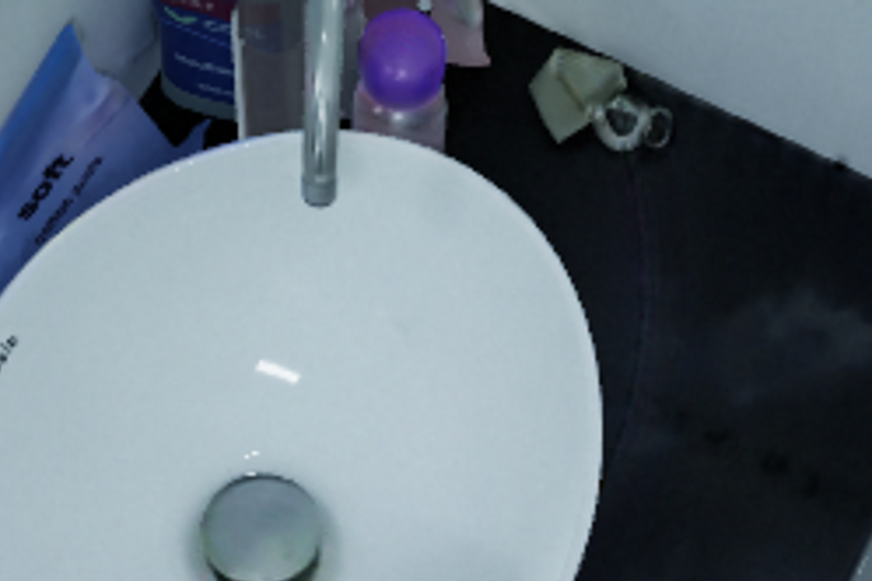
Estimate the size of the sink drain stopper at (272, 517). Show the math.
Real size ≈ 6.7 cm
Edges: (220, 570), (304, 486)
Size in the image = √((304 − 220)² + (570 − 486)²) = 119 px
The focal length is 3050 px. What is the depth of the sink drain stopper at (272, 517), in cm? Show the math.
Distance = focal length × real size / size in the image = 3050 × 6.7 / 119 = 171.7 cm
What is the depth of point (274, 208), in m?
1.663
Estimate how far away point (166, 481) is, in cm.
167.9
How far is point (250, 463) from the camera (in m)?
1.694
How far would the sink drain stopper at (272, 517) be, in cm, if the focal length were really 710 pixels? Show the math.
Distance = focal length × real size / size in the image = 710 × 6.7 / 119 = 40.0 cm
